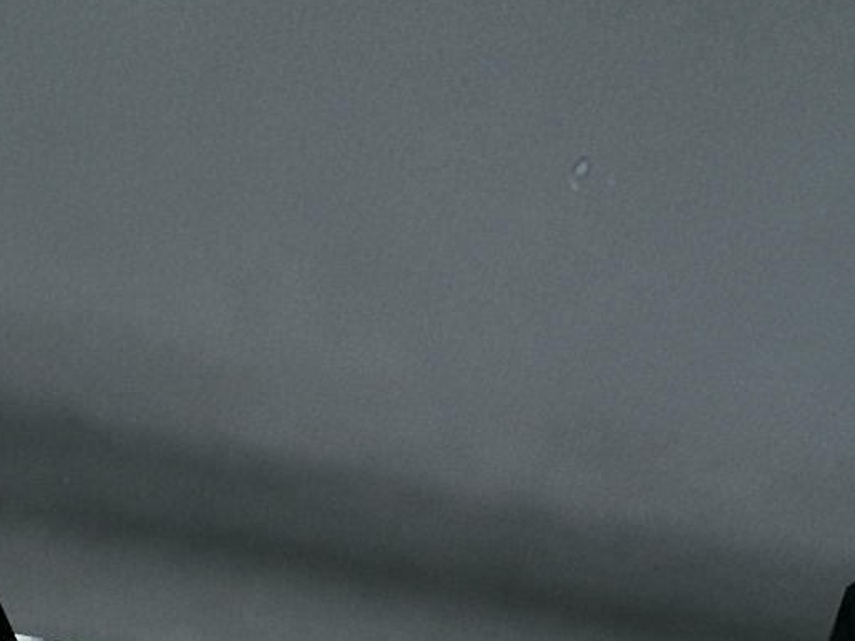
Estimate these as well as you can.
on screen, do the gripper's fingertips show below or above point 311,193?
In the photo, the gripper's fingertips are below point 311,193.

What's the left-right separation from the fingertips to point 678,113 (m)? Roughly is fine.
Just about 0.12 m right.

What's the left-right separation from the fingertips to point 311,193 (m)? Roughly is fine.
Just about 0.10 m left.

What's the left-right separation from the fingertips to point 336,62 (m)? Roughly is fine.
Just about 0.08 m left.

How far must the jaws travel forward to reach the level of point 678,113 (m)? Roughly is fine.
About 0.41 m.

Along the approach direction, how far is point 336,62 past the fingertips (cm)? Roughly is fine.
43 cm forward.

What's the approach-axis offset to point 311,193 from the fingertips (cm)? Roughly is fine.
About 41 cm along the axis.

